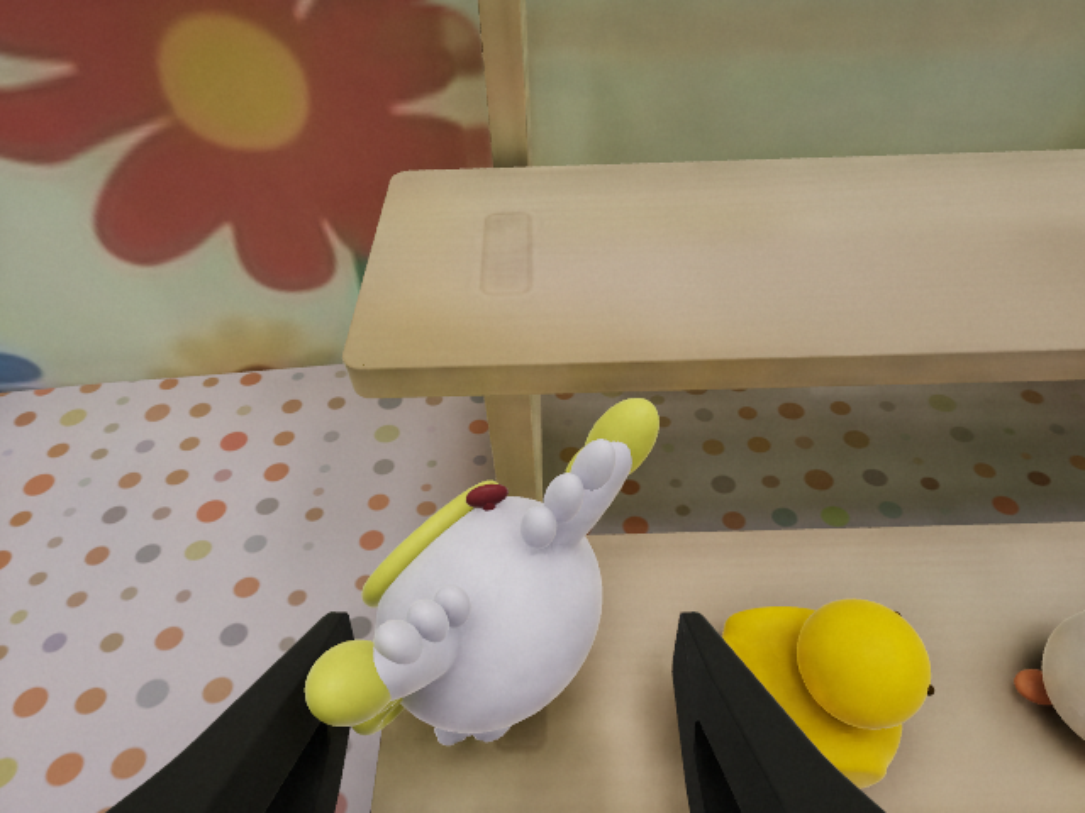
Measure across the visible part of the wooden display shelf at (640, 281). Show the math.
Actual size: about 12.9 cm
Edge pixels: (381, 212), (1015, 381)
Size in pixels = sqrt((1015 - 381)^2 + (381 - 212)^2) = 656 px
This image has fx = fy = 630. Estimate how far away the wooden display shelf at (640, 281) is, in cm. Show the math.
Depth = focal length * actual size / size in pixels = 630 * 12.9 / 656 = 12.4 cm
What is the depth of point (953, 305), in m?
0.117
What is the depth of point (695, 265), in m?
0.127
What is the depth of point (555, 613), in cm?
9.0
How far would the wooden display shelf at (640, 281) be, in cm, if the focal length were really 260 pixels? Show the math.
Depth = focal length * actual size / size in pixels = 260 * 12.9 / 656 = 5.1 cm
